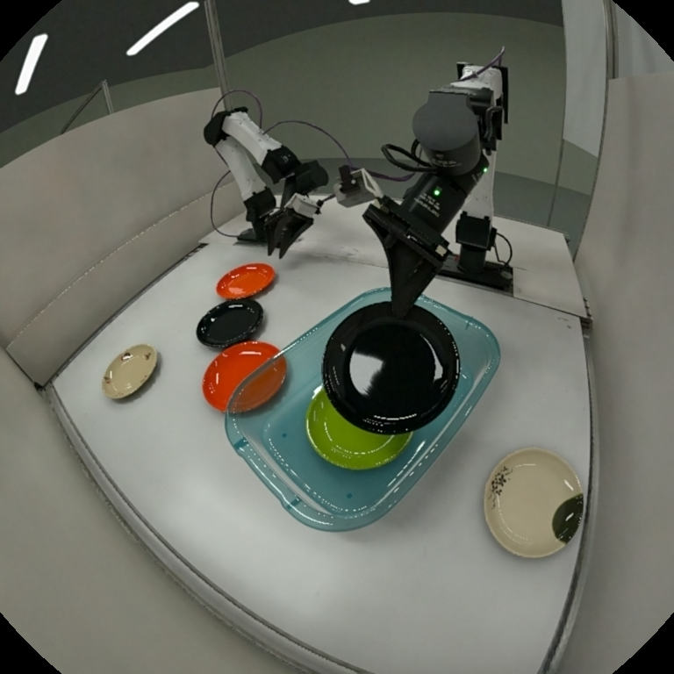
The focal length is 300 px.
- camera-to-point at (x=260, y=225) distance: 32.4 inches.
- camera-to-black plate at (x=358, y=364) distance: 13.1 inches.
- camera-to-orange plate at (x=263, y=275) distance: 28.5 inches.
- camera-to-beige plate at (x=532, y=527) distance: 10.2 inches.
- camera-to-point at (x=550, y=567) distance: 8.6 inches.
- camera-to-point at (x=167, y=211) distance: 32.4 inches.
